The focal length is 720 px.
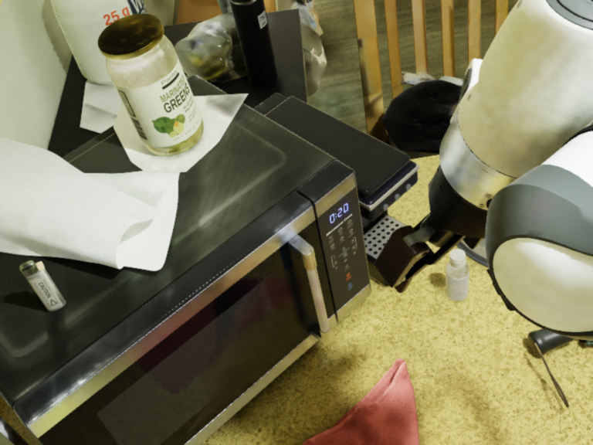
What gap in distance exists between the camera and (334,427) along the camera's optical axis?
1010 millimetres

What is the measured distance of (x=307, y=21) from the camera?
6.643ft

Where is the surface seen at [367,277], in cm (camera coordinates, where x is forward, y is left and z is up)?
(111.5, -11.0, -8.5)

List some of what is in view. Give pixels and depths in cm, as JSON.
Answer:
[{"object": "glass jar", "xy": [144, 58], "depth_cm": 90.4}, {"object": "white curled paper sheet", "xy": [116, 225], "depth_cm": 86.5}, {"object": "black water bottle", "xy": [249, 14], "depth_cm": 149.9}, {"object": "small translucent bottle", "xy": [457, 288], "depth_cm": 111.3}, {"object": "lighter", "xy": [42, 283], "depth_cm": 82.5}]

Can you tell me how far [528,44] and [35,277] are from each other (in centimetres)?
61.0

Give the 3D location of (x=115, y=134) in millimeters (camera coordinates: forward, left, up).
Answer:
(1081, 271, 131)

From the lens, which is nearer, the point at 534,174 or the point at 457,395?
the point at 534,174

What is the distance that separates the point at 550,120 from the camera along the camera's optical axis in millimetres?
436

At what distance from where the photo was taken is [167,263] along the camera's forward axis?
0.890 m

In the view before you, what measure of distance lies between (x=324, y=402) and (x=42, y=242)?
0.458 meters

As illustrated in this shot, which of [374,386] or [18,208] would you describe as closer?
[18,208]

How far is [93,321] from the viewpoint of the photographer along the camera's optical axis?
0.846 metres

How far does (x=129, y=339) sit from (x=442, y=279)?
1.822 ft

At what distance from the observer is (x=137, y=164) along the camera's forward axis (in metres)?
1.023

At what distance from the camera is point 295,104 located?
1197 mm

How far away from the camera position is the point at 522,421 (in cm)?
99.1

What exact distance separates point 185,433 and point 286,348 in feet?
0.609

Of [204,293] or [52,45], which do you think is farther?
[52,45]
